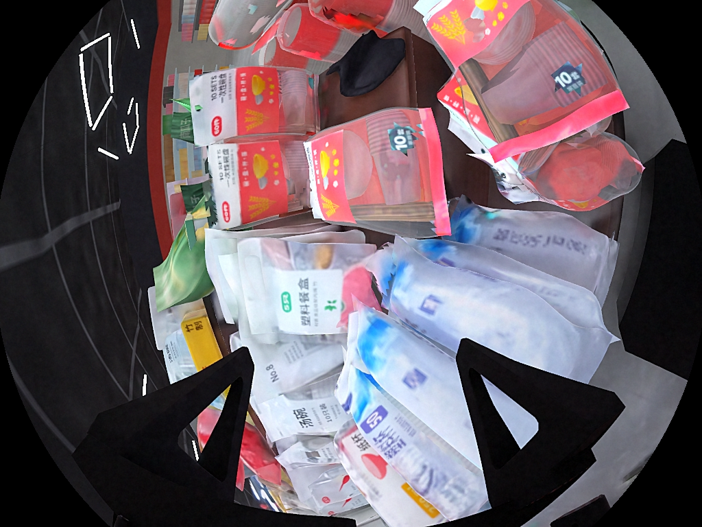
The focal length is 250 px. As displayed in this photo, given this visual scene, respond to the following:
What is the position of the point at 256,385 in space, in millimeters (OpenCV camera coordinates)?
(-148, 191, 334)

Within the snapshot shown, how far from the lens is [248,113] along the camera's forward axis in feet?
1.088

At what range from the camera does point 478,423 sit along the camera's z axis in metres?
0.078

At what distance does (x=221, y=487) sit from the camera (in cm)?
5.6

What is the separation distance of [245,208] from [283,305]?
176 mm

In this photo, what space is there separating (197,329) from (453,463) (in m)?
0.489

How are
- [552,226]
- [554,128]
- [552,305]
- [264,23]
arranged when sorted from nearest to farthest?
1. [554,128]
2. [552,305]
3. [552,226]
4. [264,23]

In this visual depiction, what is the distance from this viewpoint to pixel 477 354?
3.40 inches

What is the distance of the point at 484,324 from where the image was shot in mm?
173

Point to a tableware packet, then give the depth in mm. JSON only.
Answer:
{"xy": [597, 162], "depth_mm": 165}

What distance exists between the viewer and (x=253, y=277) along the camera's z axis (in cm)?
33.9

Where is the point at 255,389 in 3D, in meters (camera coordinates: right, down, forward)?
(-0.148, 0.195, 0.328)

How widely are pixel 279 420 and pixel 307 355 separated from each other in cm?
20.2

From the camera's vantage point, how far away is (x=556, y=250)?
204mm

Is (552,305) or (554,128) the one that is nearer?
(554,128)

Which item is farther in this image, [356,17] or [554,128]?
[356,17]

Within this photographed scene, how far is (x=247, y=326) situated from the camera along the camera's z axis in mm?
383

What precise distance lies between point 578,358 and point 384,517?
291 millimetres
